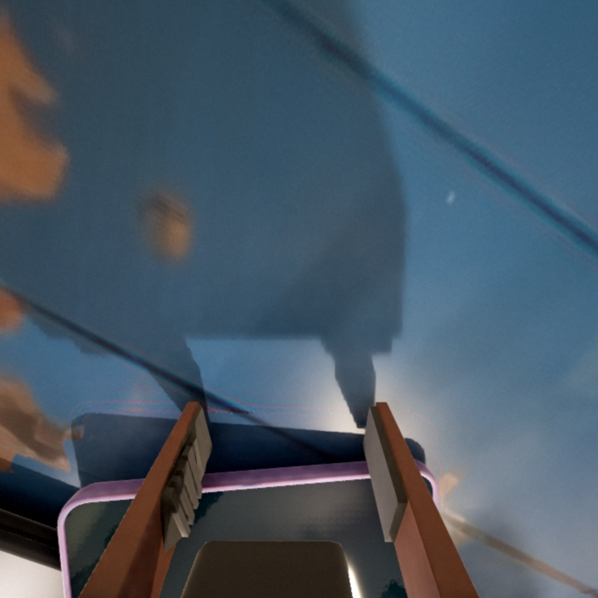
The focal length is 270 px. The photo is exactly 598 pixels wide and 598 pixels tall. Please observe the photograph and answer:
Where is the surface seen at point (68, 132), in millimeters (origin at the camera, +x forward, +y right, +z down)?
(94, -80, -57)

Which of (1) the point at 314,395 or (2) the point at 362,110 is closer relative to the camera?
(2) the point at 362,110

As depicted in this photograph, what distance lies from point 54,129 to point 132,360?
8.9cm

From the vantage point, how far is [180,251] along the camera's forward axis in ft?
0.342

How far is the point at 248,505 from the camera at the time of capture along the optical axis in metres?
0.113

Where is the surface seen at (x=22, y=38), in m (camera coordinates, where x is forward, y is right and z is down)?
(0.087, -0.088, -0.083)

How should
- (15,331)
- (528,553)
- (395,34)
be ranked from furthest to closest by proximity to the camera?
(528,553) > (15,331) > (395,34)

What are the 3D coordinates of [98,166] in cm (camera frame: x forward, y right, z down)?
(9.7, -7.1, -4.7)

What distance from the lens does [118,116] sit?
0.093 meters

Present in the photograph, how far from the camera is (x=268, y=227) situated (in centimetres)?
10.2

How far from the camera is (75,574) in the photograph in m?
0.108

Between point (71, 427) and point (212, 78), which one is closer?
point (212, 78)

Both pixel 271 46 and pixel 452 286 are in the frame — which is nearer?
pixel 271 46

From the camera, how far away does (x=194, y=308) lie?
0.361 feet

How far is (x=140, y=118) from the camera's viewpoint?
0.093 meters

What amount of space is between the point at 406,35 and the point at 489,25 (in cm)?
2.6

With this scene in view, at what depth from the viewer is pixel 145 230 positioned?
0.335 ft

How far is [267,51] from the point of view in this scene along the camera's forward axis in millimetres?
89

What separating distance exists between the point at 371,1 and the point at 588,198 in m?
0.102

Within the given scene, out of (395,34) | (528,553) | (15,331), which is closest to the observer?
(395,34)

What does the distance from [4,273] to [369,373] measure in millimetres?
153

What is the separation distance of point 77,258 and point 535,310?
0.184 meters

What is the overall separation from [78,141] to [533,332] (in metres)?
0.189
